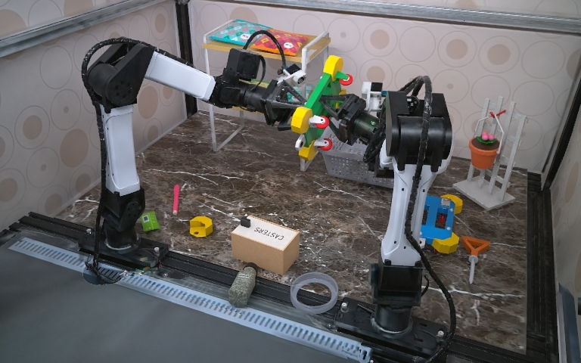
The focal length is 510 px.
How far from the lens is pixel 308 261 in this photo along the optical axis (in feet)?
3.749

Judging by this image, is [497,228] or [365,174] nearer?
[497,228]

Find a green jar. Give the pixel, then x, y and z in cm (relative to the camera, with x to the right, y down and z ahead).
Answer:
[243, 280], at (-9.3, 20.0, 102.5)

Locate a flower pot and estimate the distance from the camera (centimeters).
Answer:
[483, 157], 126.9 centimeters

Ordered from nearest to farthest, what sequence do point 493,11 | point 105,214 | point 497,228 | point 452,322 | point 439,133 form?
1. point 439,133
2. point 452,322
3. point 105,214
4. point 497,228
5. point 493,11

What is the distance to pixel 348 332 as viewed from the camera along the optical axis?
97.2 centimetres

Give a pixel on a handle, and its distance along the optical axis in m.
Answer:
[467,244], 1.176 m

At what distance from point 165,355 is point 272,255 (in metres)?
0.296

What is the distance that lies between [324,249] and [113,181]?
0.485 meters

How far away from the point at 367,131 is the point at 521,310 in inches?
18.79

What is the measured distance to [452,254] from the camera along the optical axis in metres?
1.168

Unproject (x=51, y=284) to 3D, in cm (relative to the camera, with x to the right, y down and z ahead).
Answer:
(-49.7, 21.5, 106.3)

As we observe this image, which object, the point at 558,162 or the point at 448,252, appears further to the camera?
the point at 558,162

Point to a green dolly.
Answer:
(333,85)

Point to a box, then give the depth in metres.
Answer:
[268,254], 1.091 metres

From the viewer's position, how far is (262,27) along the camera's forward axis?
144.9 centimetres

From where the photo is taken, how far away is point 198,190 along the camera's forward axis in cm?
138.1

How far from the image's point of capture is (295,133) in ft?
5.527

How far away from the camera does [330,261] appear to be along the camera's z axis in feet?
3.752

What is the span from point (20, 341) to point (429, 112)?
0.824 metres

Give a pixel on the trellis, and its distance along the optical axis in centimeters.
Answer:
[479,193], 136.8 centimeters

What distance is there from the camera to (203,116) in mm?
1792

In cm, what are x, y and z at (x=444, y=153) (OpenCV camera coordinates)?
(23.3, -4.3, 77.4)
